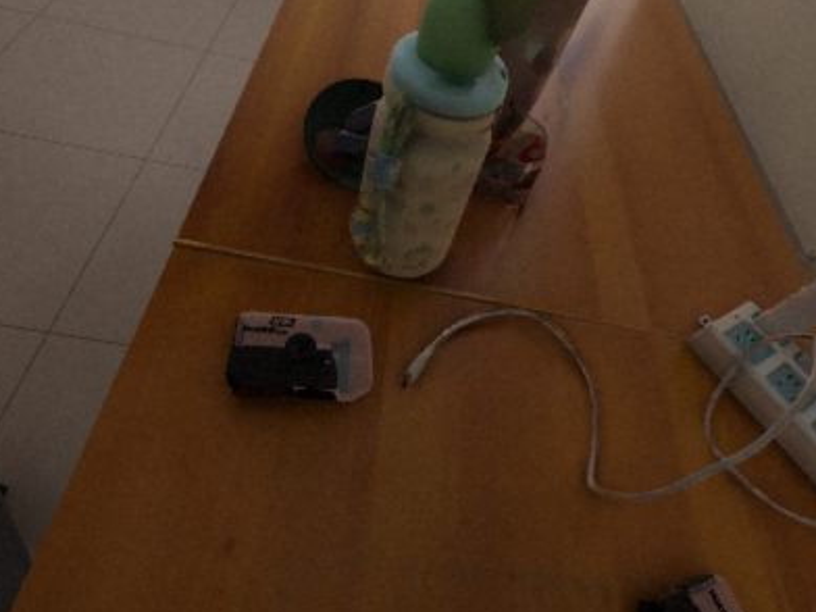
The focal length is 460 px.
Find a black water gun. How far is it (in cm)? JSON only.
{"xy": [313, 367], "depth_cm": 30.5}
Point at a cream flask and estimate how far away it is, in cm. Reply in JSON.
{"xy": [390, 225], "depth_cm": 32.9}
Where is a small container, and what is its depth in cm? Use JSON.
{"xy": [529, 157], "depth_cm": 42.1}
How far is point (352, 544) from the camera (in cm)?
27.8
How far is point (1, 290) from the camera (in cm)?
111.0
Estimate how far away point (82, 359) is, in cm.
105.7
